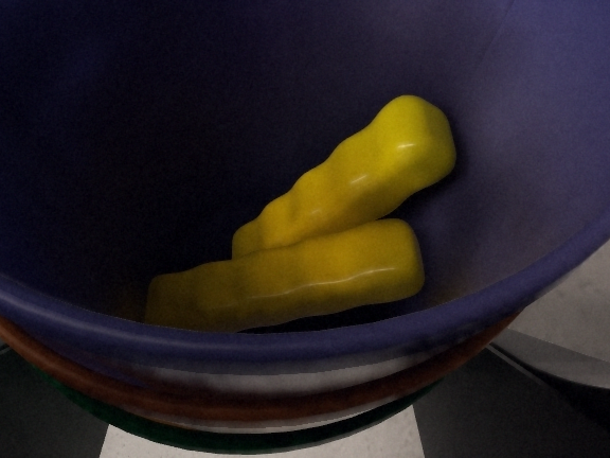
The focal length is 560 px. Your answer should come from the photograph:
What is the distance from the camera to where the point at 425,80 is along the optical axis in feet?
0.304

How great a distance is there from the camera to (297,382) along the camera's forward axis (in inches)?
1.60

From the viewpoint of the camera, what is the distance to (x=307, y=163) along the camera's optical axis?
121mm

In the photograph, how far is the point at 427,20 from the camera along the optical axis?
8.7 centimetres

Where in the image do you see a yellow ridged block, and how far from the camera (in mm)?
(255, 287), 98 mm

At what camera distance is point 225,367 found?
0.035 metres

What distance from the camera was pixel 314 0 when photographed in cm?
9.4

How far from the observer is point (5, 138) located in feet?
0.230

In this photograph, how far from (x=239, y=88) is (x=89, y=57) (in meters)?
0.030

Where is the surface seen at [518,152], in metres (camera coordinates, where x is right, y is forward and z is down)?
(0.028, 0.075, -0.010)

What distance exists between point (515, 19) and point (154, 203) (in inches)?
2.84

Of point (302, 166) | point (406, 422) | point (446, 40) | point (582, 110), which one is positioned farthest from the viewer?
point (406, 422)

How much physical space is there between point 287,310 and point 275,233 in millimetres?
15

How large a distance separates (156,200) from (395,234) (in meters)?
0.049

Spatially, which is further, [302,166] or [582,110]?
[302,166]

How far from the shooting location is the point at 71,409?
98mm

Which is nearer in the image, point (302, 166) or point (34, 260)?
point (34, 260)

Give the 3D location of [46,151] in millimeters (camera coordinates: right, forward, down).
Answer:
(-37, 79, -11)
